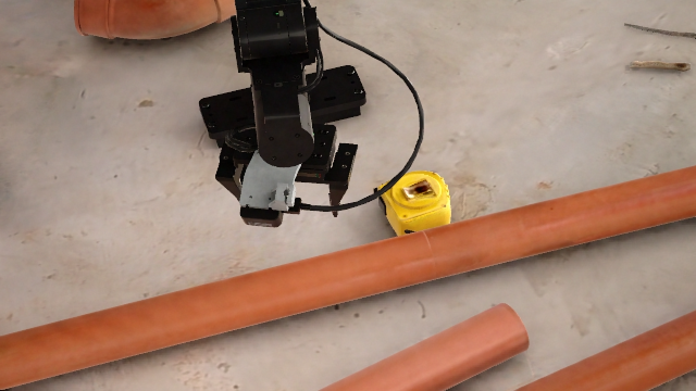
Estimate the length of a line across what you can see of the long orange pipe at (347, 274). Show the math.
True size ≈ 5.6 cm
Edge pixels: (341, 250), (353, 299)
Size in pixels = sqrt((353 - 341)^2 + (299 - 250)^2) = 50 px
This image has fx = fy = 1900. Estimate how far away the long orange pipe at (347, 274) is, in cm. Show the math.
Depth = focal length * true size / size in pixels = 1900 * 5.6 / 50 = 212.8 cm
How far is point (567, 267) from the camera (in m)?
2.124
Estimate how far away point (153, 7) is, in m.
2.402
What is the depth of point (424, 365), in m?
1.964
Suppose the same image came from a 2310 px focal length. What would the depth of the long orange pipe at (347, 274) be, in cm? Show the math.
Depth = focal length * true size / size in pixels = 2310 * 5.6 / 50 = 258.7 cm
